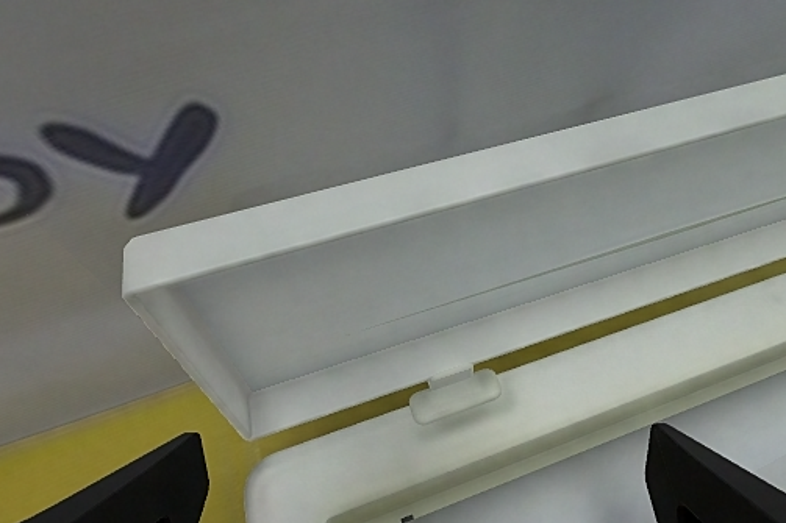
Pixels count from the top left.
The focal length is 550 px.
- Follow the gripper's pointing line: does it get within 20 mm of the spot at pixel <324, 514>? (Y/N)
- N
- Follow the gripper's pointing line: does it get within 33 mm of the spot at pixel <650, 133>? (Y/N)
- N
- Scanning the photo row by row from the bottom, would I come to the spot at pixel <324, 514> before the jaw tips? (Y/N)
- Y.
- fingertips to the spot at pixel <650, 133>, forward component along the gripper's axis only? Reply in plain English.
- The axial distance from the jaws to the spot at pixel <650, 133> is 24 mm.
